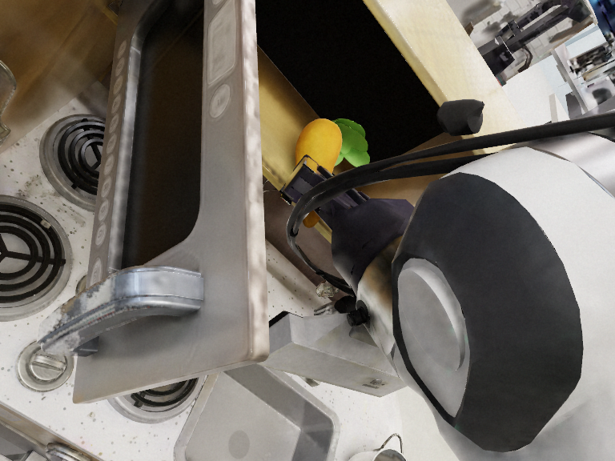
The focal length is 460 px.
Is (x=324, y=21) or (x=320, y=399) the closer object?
(x=324, y=21)

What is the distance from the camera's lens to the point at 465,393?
152 millimetres

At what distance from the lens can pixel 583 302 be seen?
0.125 metres

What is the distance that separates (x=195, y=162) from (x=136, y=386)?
0.110 m

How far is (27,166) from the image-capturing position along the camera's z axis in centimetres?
53.0

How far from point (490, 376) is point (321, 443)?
2.117 feet

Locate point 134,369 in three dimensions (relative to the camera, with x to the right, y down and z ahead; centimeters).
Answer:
(-7.9, 6.3, 21.2)

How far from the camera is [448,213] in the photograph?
151mm

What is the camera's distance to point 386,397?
0.845 meters

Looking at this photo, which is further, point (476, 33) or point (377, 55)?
point (476, 33)

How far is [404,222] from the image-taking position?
0.297 metres

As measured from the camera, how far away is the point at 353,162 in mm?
489

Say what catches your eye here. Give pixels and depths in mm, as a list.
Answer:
- carrot toy (317, 141): 432 mm
- microwave door (209, 210): 198 mm
- hob knob (52, 370): 468 mm

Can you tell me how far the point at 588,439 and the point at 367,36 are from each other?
41.4 centimetres

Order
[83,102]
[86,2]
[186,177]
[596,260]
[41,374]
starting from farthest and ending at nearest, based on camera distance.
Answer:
[83,102] > [41,374] > [86,2] > [186,177] > [596,260]

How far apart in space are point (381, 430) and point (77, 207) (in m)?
0.605

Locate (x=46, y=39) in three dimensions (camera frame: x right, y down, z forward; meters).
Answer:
(-0.182, -0.133, 0.324)

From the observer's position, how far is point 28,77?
0.362m
